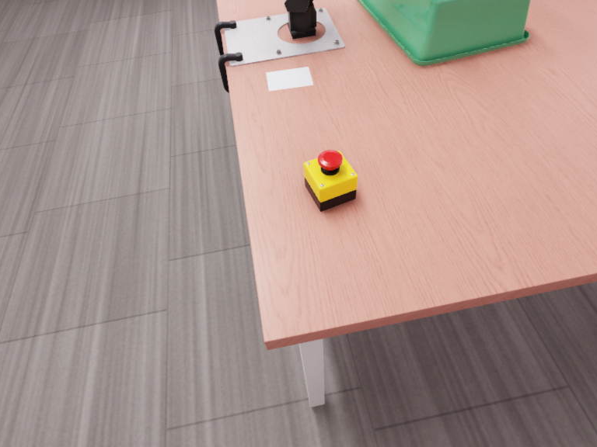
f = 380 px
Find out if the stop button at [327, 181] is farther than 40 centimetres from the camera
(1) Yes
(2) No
(1) Yes
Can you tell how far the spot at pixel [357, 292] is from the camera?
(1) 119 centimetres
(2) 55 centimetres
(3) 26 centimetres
(2) 55 centimetres
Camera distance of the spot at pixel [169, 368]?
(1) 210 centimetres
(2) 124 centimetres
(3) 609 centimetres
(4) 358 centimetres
(2) 124 centimetres
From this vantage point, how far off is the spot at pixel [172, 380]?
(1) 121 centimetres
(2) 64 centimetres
(1) 121 centimetres
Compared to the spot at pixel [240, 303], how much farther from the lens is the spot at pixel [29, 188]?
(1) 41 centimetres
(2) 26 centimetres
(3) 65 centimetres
(1) 41 centimetres
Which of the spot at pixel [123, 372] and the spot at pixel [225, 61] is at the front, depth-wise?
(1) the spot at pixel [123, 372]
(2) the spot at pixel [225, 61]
(2) the spot at pixel [225, 61]
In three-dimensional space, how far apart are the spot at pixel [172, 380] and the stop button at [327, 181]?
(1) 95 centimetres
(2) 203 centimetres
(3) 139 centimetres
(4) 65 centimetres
(1) 95 centimetres
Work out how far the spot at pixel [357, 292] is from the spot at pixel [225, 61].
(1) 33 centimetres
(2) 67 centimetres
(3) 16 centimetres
(2) 67 centimetres
